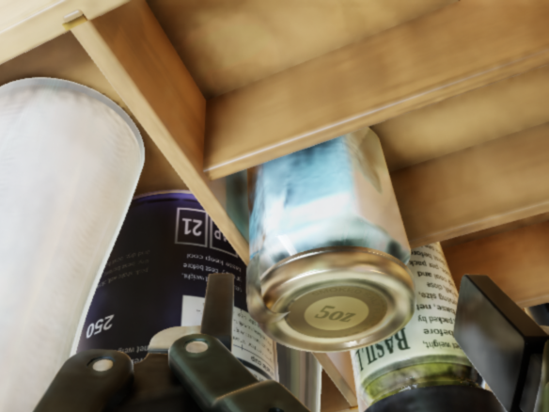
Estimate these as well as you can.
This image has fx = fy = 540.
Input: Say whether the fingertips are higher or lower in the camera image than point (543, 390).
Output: higher
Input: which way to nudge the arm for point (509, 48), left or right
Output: right
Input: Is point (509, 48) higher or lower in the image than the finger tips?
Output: higher
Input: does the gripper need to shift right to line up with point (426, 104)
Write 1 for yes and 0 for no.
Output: 1
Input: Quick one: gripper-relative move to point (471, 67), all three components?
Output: 34mm right; 67mm up; 7mm forward
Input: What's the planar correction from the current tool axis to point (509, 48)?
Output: 44mm right; 72mm up
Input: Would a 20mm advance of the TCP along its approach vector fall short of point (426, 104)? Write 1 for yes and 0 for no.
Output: 0
